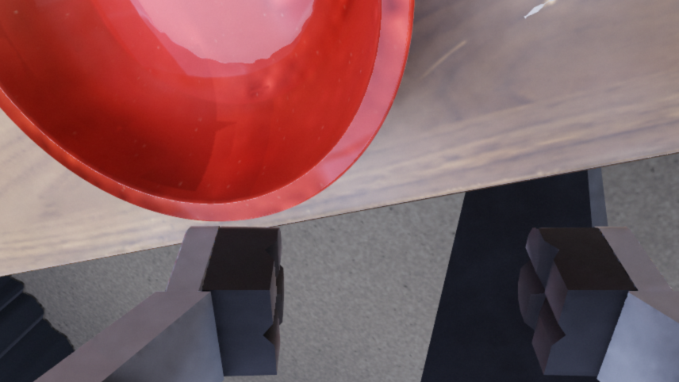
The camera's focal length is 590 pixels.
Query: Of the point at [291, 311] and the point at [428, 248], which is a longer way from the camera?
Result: Farther: the point at [291, 311]
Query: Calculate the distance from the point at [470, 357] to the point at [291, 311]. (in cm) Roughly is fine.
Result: Around 115 cm.
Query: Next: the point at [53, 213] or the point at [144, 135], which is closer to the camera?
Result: The point at [144, 135], I think.
